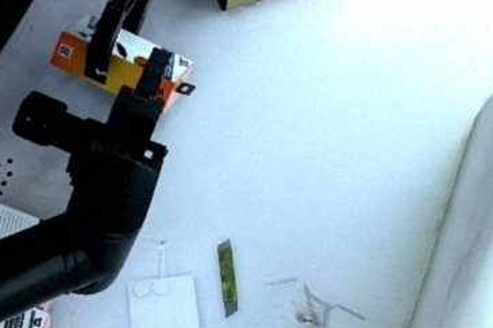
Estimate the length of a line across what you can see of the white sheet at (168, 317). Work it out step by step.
True span ≈ 8.1 cm
Opposite edges: (131, 322), (197, 315)
Span in the image = √((197 − 131)² + (322 − 315)²) = 66 px
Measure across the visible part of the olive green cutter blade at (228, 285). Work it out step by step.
True span ≈ 9.4 cm
Opposite edges: (223, 241), (232, 314)
Span in the image = √((232 − 223)² + (314 − 241)²) = 74 px
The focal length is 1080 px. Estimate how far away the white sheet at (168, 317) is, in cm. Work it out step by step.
Depth = focal length × true span / span in the image = 1080 × 8.1 / 66 = 132.5 cm
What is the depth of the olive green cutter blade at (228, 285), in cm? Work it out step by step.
Depth = focal length × true span / span in the image = 1080 × 9.4 / 74 = 137.2 cm
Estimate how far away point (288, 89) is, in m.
1.535
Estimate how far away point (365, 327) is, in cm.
137.1
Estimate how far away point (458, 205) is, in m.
1.390
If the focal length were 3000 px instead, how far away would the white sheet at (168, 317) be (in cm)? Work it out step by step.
Depth = focal length × true span / span in the image = 3000 × 8.1 / 66 = 368.2 cm
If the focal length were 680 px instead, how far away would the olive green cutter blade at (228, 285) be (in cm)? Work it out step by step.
Depth = focal length × true span / span in the image = 680 × 9.4 / 74 = 86.4 cm
